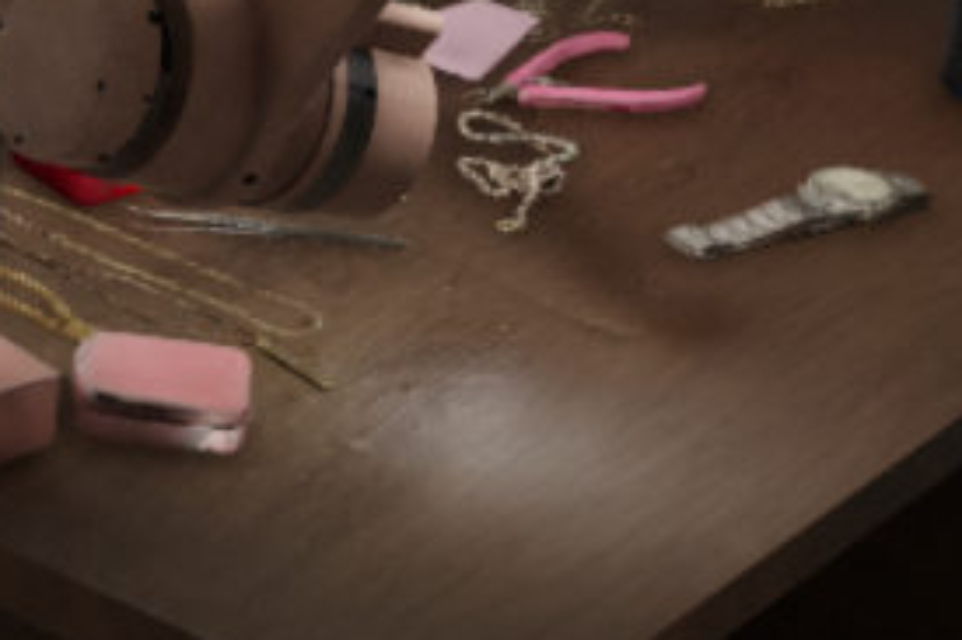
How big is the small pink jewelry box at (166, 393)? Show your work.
Physical size: about 6.3 cm
Endpoints: (74, 382), (251, 404)
Apparent size = sqrt((251 - 74)^2 + (404 - 382)^2) = 178 px
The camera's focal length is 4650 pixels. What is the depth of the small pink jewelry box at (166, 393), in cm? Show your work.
Depth = focal length * physical size / apparent size = 4650 * 6.3 / 178 = 164.6 cm
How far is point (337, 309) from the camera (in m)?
1.77
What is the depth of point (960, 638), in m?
2.77
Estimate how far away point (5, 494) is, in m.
1.63
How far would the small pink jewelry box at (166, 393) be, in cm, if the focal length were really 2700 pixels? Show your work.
Depth = focal length * physical size / apparent size = 2700 * 6.3 / 178 = 95.6 cm
